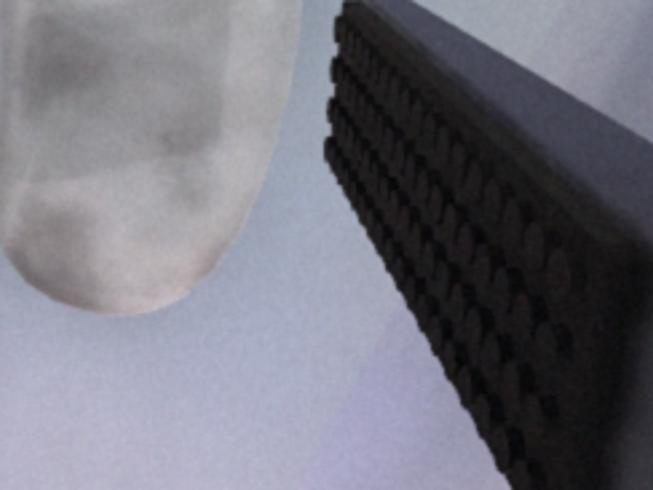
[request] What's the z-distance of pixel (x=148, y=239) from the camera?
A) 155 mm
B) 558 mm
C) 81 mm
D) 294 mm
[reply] A
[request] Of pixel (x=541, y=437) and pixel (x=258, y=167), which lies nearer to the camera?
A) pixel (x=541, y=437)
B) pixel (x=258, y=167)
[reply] A
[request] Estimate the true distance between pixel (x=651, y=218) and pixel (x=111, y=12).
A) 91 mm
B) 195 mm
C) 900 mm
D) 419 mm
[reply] A
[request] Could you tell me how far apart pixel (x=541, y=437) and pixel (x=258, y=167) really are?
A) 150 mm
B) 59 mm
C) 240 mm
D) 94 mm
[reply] D
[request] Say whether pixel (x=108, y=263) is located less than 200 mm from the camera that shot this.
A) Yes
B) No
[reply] A
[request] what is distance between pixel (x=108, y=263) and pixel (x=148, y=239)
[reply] 7 mm
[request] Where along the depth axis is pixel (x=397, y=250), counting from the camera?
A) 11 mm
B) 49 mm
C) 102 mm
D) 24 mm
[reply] C
